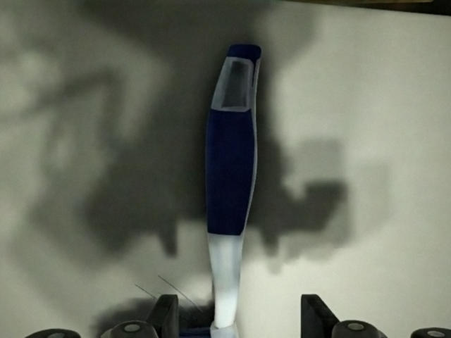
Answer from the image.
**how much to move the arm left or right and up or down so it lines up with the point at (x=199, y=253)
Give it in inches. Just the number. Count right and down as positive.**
(-0.8, -0.6)

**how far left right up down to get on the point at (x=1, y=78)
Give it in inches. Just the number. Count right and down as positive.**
(-5.1, -4.4)

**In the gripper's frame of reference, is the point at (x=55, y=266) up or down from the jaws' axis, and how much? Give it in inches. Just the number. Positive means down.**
-0.3

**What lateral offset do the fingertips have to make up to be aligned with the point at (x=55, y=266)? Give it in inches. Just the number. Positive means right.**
-3.9

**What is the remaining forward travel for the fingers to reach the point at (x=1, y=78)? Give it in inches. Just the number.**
2.6

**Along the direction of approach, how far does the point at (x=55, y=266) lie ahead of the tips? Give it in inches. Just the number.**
2.6

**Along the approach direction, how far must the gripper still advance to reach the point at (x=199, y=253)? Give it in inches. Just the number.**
2.6

